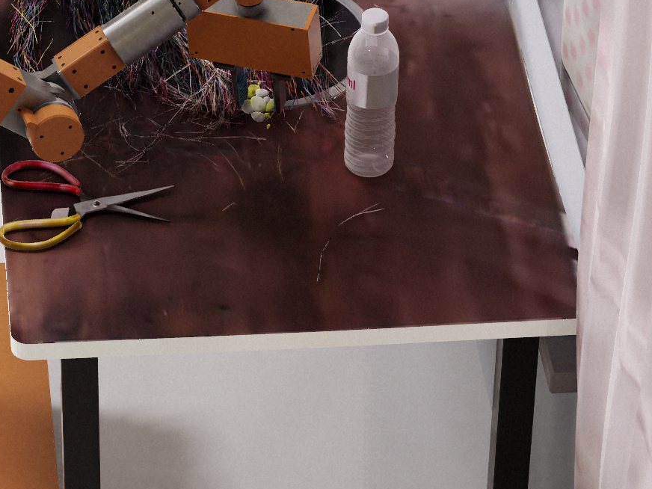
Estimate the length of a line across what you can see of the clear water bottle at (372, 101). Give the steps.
Real size ≈ 6.2 cm
Edge pixels: (346, 100), (396, 102)
Size in pixels = sqrt((396 - 346)^2 + (102 - 100)^2) = 50 px
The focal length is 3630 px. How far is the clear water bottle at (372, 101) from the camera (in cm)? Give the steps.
Distance from the camera = focal length * real size / size in pixels = 3630 * 6.2 / 50 = 450.1 cm
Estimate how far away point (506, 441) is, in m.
4.526
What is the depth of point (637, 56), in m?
3.908
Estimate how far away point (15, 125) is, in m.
4.205
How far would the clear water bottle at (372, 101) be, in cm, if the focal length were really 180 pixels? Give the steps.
Distance from the camera = focal length * real size / size in pixels = 180 * 6.2 / 50 = 22.3 cm
